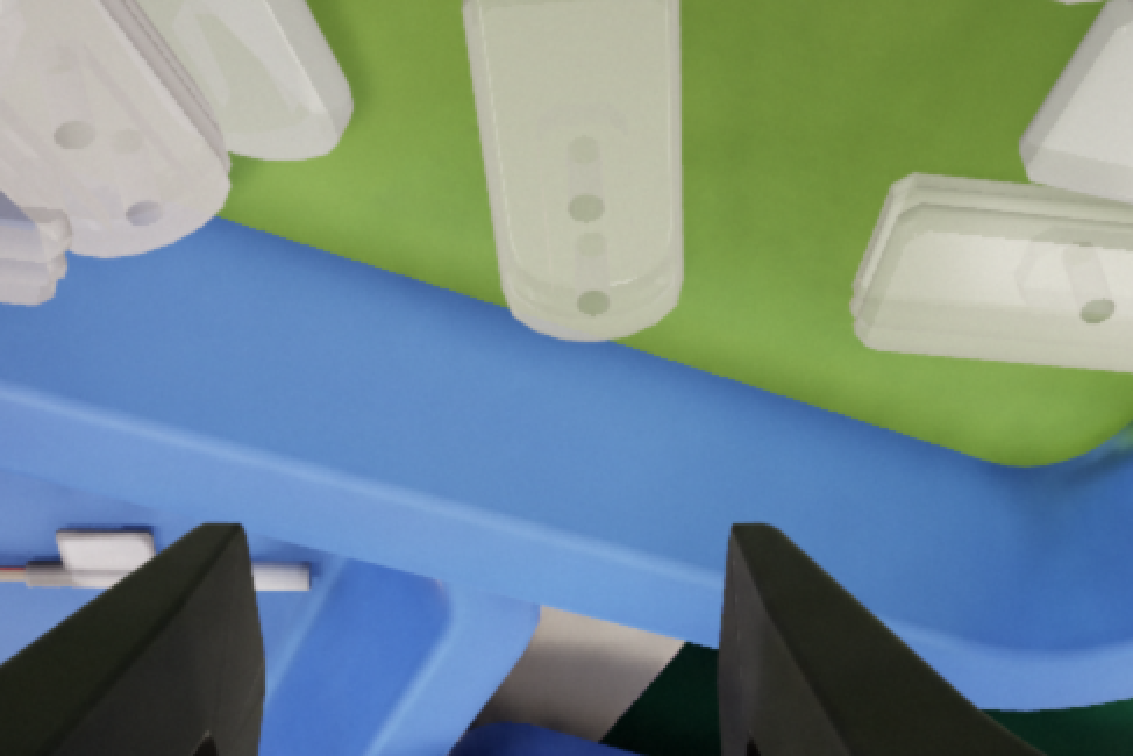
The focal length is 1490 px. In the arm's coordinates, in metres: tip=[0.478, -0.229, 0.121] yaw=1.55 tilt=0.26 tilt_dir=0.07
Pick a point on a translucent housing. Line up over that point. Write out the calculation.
Translucent housing: pixel (615, 152)
Spot straight below the gripper: (491, 28)
Offset right in the picture ≈ 0.012 m
Offset up in the picture ≈ -0.015 m
Picture right, in the arm's axes = (cos(yaw), sin(yaw)) = (cos(1.55), sin(1.55)) = (0.021, 1.000)
Picture up, in the arm's axes = (-sin(yaw), cos(yaw)) = (-1.000, 0.021)
Move = offset right * picture right + offset up * picture up = 0.012 * (0.021, 1.000) + (-0.015) * (-1.000, 0.021) = (0.015, 0.012) m
New position = tip + move = (0.478, -0.229) + (0.015, 0.012) = (0.493, -0.217) m
Distance to move = sqrt(0.015^2 + 0.012^2) = 0.019 m
Already lined up (within 0.02 m)? 0.019 < 0.02, so yes
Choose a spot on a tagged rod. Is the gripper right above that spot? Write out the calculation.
Tagged rod: pixel (91, 564)
Spot straight below the gripper: (491, 28)
Offset right in the picture ≈ -0.072 m
Offset up in the picture ≈ -0.119 m
Picture right, in the arm's axes = (cos(yaw), sin(yaw)) = (cos(1.55), sin(1.55)) = (0.021, 1.000)
Picture up, in the arm's axes = (-sin(yaw), cos(yaw)) = (-1.000, 0.021)
Move = offset right * picture right + offset up * picture up = -0.072 * (0.021, 1.000) + (-0.119) * (-1.000, 0.021) = (0.117, -0.074) m
New position = tip + move = (0.478, -0.229) + (0.117, -0.074) = (0.595, -0.303) m
Distance to move = sqrt(0.117^2 + (-0.074)^2) = 0.138 m
Lined up (within 0.02 m)? 0.138 >= 0.02, so no
